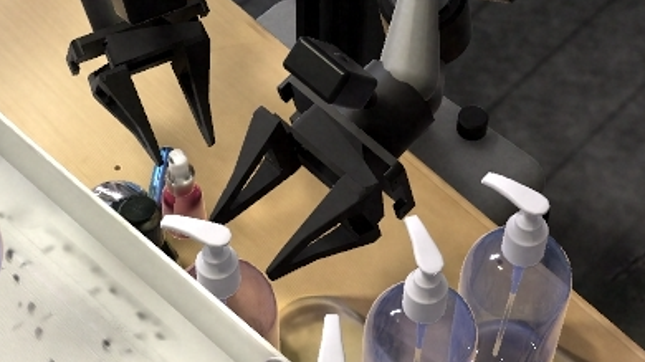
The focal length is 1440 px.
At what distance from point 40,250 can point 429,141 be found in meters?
1.153

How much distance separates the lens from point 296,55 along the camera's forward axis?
2.729 ft

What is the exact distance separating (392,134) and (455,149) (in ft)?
3.184

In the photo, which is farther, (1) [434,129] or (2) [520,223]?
(1) [434,129]

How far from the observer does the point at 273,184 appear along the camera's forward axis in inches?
37.08

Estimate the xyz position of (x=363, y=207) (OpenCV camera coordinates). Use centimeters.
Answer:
(2.5, 1.6, 87.5)

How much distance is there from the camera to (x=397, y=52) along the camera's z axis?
90.6 centimetres

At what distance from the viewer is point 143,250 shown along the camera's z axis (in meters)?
0.719

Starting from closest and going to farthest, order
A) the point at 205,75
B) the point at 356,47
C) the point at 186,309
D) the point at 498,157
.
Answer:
1. the point at 186,309
2. the point at 205,75
3. the point at 356,47
4. the point at 498,157

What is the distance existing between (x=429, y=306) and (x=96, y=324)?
0.735ft

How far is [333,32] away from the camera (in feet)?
5.526

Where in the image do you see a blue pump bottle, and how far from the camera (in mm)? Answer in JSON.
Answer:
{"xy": [422, 351], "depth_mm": 886}

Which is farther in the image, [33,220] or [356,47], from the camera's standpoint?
[356,47]

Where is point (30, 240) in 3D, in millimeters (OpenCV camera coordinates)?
(-154, 31, 762)

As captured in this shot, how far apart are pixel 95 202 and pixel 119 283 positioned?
47 millimetres

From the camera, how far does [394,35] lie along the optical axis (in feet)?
2.989

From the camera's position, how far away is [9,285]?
74.6 cm

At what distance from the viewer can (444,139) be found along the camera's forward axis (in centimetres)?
187.3
